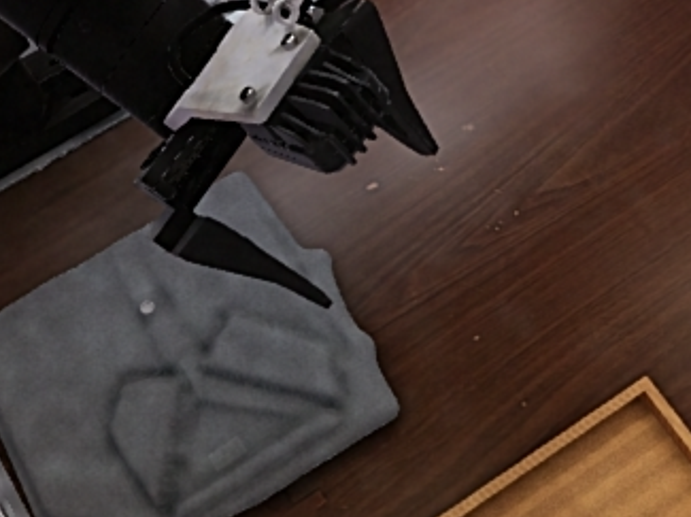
Prompt: Tell me the distance from the viewpoint to the spot at pixel 662,190. Tell me briefly.
Response: About 647 mm from the camera.

Prompt: How much distance separates the camera from the spot at pixel 385,7? Tell me briefly.
Response: It's about 731 mm away.

Prompt: Say the depth of the spot at pixel 247,424. Tell me briefly.
Response: Looks like 578 mm.

Prompt: So how far away from us is the spot at pixel 449,28 in this picture? Tell me briefly.
Response: Approximately 719 mm.

